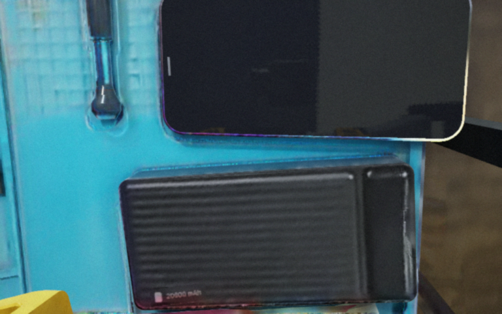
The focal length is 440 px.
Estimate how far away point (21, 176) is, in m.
0.23
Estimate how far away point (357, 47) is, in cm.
20.1
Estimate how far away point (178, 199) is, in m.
0.20
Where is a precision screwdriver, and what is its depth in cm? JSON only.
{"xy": [102, 9], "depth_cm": 20.5}
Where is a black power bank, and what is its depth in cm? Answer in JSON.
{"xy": [278, 213], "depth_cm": 19.9}
